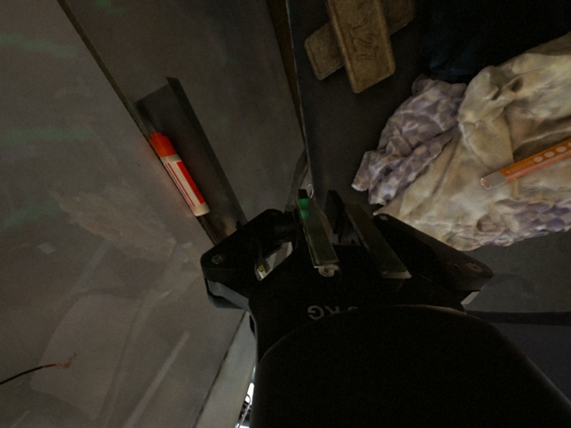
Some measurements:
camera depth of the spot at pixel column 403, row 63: 26.6 centimeters
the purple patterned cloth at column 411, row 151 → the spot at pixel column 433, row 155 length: 3.0 centimeters
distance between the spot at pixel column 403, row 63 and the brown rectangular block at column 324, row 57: 11.2 centimeters
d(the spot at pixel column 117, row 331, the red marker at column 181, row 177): 19.3 centimeters
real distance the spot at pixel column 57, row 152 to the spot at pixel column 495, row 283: 202.0 centimeters
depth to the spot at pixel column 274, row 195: 61.0 centimeters
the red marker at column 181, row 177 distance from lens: 27.5 centimeters
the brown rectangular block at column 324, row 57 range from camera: 25.9 centimeters
